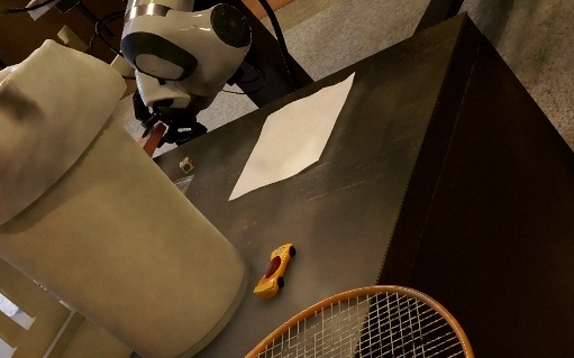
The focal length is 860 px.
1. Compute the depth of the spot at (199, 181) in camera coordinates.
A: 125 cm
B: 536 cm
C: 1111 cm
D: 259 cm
A
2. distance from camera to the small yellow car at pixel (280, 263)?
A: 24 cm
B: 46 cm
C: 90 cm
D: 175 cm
C
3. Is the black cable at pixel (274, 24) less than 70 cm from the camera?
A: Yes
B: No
B
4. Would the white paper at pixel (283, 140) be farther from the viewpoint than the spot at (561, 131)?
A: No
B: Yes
A
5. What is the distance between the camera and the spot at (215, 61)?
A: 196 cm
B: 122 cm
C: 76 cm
B
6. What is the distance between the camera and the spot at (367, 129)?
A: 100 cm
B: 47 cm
A
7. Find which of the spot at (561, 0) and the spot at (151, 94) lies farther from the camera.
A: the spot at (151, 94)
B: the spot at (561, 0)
B
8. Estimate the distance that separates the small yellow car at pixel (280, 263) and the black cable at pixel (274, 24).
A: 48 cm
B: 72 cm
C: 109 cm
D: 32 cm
A
